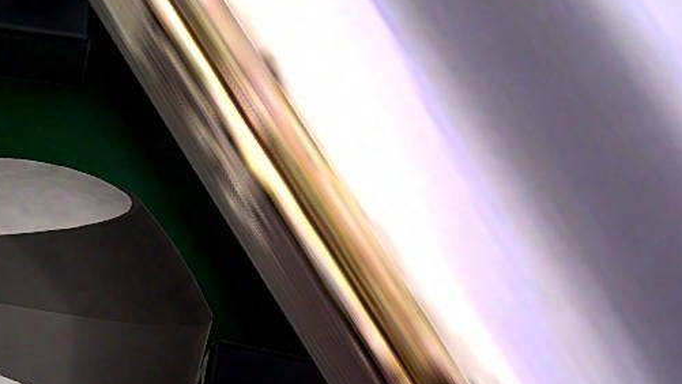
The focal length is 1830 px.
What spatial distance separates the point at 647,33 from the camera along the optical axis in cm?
38.9

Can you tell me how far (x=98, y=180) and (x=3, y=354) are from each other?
6.4 centimetres

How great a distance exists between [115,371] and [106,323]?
0.48 inches

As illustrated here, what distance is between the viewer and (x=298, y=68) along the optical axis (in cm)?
37.2

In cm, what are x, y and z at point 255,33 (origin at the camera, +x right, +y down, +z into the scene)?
(-1.7, -3.2, 37.2)

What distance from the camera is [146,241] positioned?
433mm

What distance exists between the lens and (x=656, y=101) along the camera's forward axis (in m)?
0.385

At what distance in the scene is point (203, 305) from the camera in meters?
0.447

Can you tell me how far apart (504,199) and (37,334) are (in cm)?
10.9

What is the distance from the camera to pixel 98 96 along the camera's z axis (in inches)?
30.96

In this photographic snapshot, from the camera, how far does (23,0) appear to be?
730 mm

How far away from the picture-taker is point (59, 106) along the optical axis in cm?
78.2

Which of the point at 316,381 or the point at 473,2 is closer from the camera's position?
the point at 473,2

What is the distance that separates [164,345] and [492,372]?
0.308ft

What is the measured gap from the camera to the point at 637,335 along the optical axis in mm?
369

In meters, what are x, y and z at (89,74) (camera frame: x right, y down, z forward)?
(-0.109, -0.051, 0.788)

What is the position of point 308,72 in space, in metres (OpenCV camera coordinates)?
(-0.007, -0.024, 0.372)

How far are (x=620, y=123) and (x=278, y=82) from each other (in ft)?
0.236

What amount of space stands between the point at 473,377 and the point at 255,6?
0.087m
